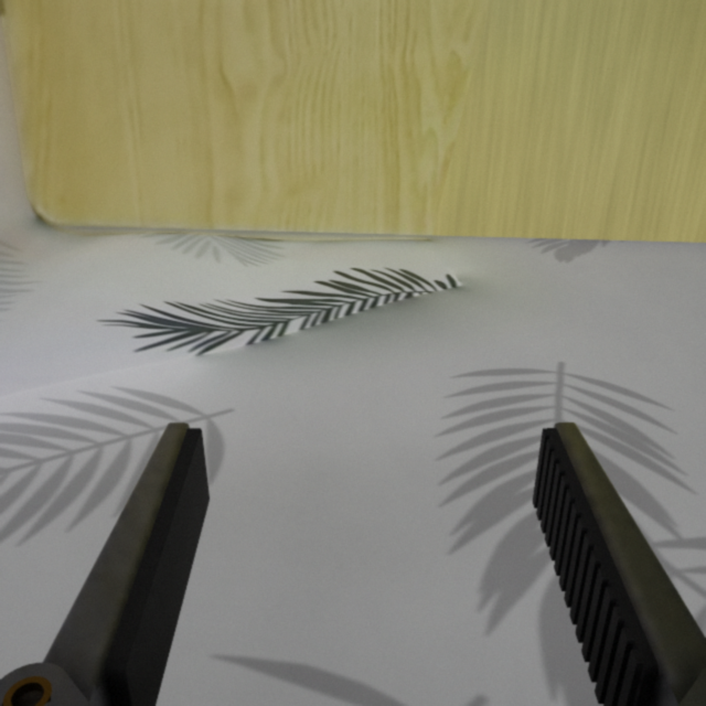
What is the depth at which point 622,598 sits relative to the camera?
0.393ft

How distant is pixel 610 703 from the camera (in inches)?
4.73

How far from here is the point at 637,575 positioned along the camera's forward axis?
0.123 meters

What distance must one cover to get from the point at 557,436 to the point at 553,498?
0.045 ft

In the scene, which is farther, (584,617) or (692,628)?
(584,617)

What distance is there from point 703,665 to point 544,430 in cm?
6.2

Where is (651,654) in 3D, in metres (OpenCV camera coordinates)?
(0.044, 0.044, 0.110)

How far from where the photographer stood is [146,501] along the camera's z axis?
0.459 ft

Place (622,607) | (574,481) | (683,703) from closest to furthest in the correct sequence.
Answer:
1. (683,703)
2. (622,607)
3. (574,481)

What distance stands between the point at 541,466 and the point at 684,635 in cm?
5.6

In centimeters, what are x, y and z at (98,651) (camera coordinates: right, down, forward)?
(-3.7, 4.4, 11.0)

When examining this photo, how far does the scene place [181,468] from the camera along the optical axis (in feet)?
0.493

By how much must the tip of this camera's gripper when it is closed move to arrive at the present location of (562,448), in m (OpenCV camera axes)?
(0.039, 0.001, -0.023)

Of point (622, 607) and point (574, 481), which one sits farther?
point (574, 481)

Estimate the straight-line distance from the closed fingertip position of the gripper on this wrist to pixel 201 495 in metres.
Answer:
0.042

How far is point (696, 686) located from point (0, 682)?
92mm

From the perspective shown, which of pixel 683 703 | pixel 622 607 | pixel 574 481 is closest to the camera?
pixel 683 703

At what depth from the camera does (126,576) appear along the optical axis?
0.123 meters

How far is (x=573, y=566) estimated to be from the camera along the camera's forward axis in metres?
0.141

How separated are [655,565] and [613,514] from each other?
0.013m

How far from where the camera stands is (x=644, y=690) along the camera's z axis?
0.110 metres

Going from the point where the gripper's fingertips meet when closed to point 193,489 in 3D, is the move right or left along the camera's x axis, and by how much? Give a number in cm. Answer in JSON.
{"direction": "left", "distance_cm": 3.7}

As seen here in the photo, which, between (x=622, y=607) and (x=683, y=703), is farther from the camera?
(x=622, y=607)

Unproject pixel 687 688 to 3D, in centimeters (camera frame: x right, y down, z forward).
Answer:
(4.6, 4.7, 10.4)

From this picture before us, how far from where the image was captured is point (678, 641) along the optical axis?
0.365 ft

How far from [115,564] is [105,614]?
11 millimetres
